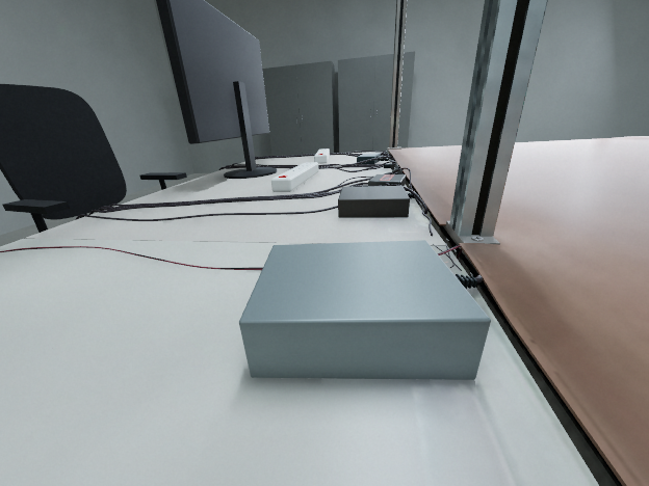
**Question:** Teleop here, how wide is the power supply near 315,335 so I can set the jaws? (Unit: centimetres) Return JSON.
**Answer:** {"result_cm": 14.8}

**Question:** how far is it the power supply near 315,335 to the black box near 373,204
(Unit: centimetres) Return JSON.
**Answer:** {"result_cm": 34.3}

